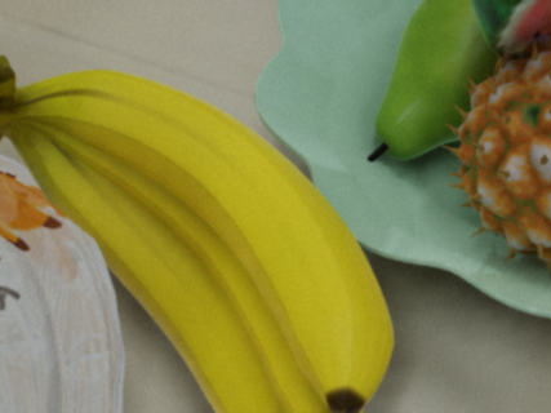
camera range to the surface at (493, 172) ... 0.305 m
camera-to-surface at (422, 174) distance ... 0.384 m
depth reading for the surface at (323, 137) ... 0.356 m
